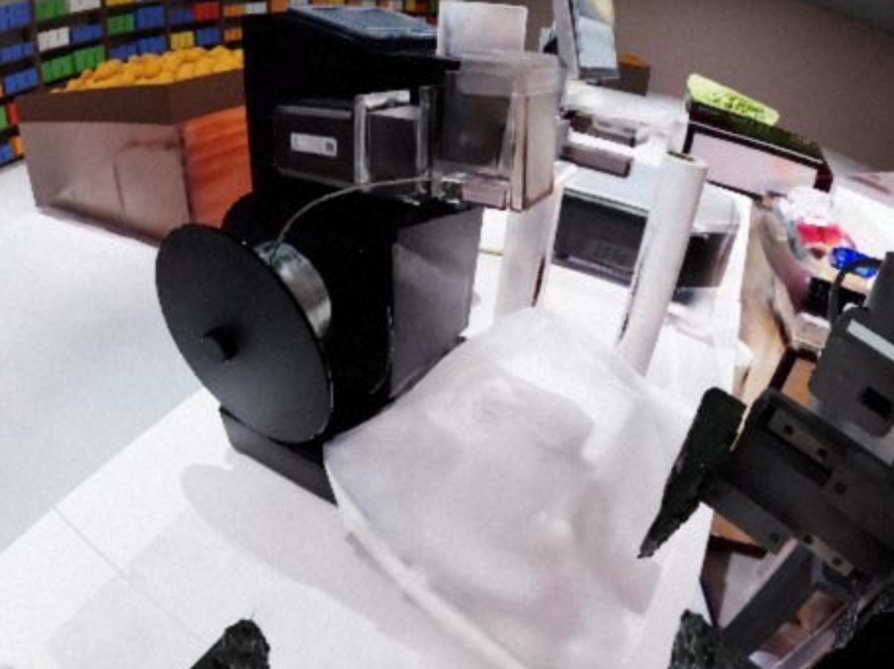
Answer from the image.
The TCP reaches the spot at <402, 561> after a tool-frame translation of 3.5 centimeters to the left, 20.7 centimeters down and 21.6 centimeters forward.
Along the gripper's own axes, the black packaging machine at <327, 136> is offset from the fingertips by 7.7 centimeters to the left, 8.5 centimeters up and 28.2 centimeters forward.
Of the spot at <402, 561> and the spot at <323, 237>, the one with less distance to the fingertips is the spot at <402, 561>.
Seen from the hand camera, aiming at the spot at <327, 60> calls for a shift up.
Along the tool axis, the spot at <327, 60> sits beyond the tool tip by 34.9 centimeters.
